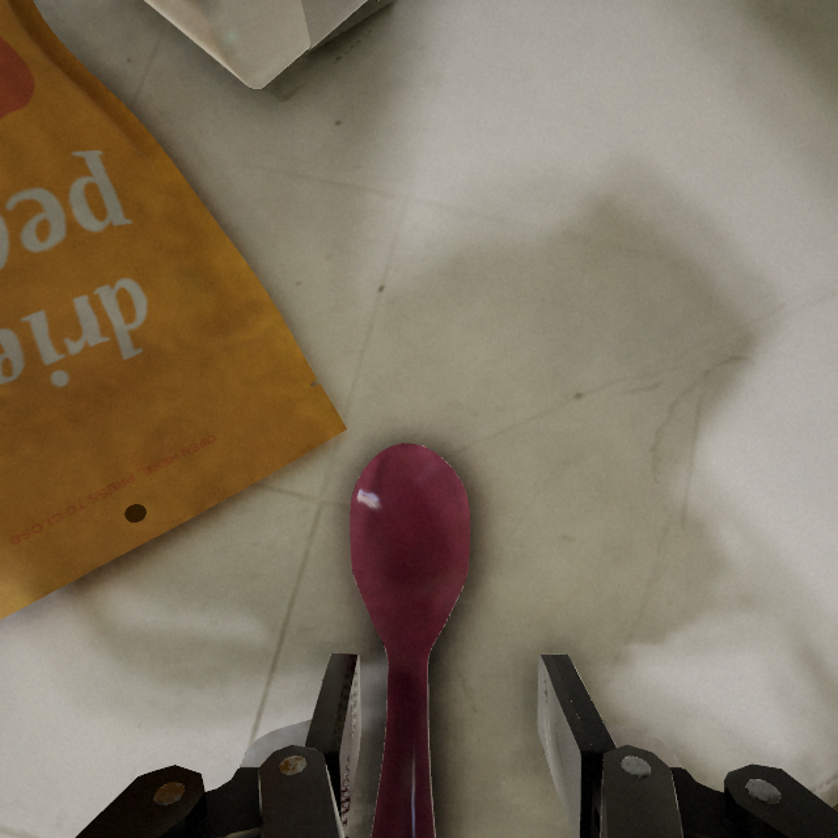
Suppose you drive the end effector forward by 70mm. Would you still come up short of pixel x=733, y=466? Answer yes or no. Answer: no
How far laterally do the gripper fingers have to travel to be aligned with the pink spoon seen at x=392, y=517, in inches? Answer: left: 0.6in
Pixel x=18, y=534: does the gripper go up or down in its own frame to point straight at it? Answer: up
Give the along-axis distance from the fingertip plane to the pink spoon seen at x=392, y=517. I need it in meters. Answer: 0.030m
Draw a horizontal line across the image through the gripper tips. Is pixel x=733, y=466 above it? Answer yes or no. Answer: yes
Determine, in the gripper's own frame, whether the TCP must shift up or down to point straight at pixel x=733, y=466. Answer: up
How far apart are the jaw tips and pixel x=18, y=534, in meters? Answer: 0.127m
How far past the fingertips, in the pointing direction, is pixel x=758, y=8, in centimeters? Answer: 9.5cm
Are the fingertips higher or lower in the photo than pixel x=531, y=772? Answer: higher
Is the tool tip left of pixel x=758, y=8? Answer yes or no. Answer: yes
